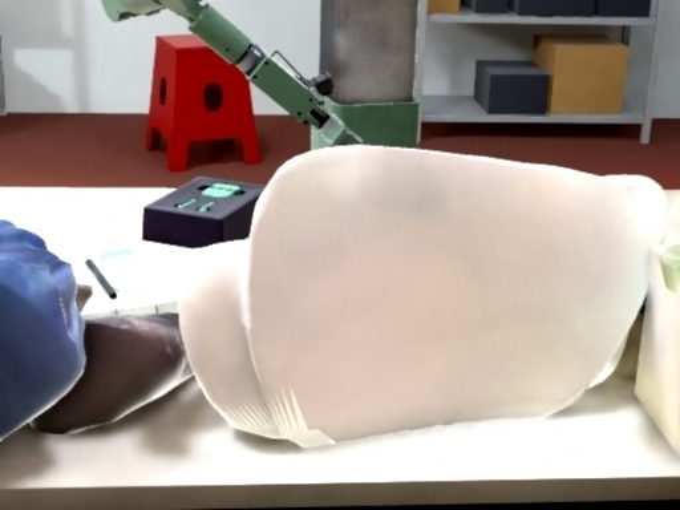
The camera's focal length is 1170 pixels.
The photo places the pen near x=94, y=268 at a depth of 132.7 cm.
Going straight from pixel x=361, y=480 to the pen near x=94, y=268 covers 46.4 cm.
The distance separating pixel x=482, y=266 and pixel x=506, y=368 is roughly 10.9 cm.
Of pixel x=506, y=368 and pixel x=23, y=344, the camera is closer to pixel x=23, y=344.
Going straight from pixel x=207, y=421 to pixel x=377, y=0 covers 88.2 cm.
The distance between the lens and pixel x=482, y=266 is 109.5 cm.
